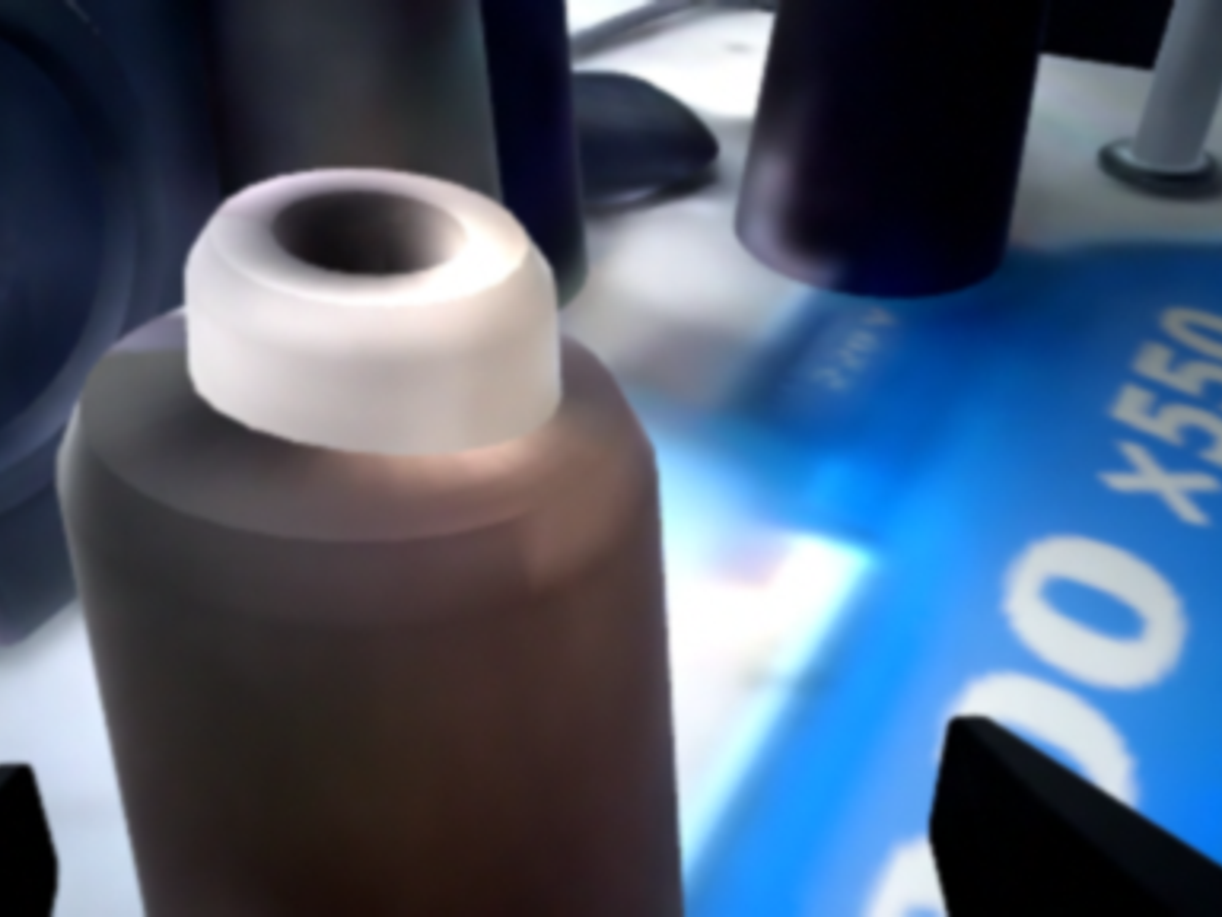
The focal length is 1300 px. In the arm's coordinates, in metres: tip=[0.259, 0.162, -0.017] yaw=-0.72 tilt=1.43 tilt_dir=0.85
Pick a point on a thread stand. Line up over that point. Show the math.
Thread stand: pixel (1188, 58)
Going straight down, the gripper lands: below the picture
Offset right in the picture ≈ 0.179 m
Offset up in the picture ≈ 0.254 m
Picture right, in the arm's axes = (cos(yaw), sin(yaw)) = (cos(-0.72), sin(-0.72)) = (0.752, -0.659)
Picture up, in the arm's axes = (-sin(yaw), cos(yaw)) = (0.659, 0.752)
Move = offset right × picture right + offset up × picture up = 0.179 × (0.752, -0.659) + 0.254 × (0.659, 0.752) = (0.302, 0.073) m
New position = tip + move = (0.259, 0.162) + (0.302, 0.073) = (0.561, 0.235) m
Length of the move = √(0.302² + 0.073²) = 0.311 m
Lined up already (within 0.02 m)? 0.311 ≥ 0.02, so no
